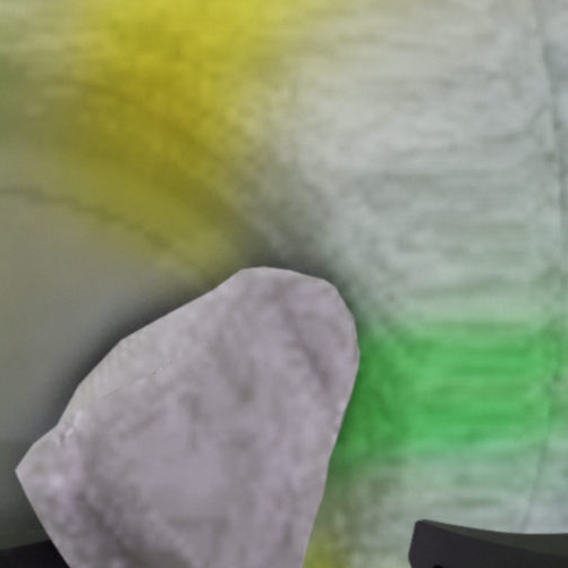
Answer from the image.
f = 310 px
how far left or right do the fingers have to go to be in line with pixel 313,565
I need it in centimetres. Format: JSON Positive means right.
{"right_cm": 2.6}
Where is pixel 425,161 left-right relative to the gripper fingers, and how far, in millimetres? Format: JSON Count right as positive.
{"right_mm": 60}
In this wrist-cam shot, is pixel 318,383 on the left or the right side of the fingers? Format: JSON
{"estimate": "right"}
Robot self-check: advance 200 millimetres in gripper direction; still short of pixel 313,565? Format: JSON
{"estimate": false}
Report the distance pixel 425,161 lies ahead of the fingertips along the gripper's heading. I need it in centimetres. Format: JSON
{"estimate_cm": 2.6}
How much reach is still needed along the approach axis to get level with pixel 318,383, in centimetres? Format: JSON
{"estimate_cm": 5.8}
